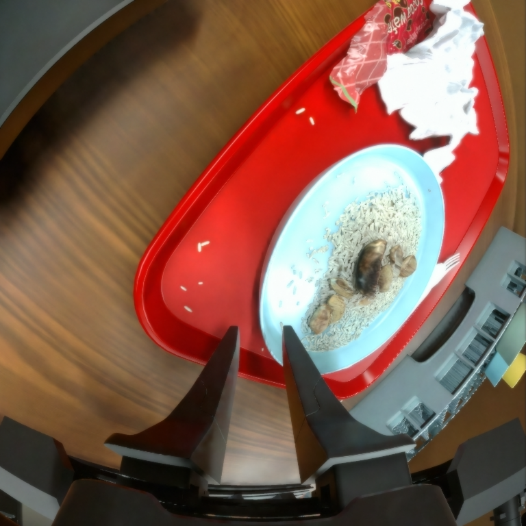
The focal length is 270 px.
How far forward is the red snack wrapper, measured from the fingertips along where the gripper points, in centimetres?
9
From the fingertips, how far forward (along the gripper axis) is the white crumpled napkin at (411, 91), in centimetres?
9
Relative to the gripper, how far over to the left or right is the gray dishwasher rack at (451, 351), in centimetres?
right by 28
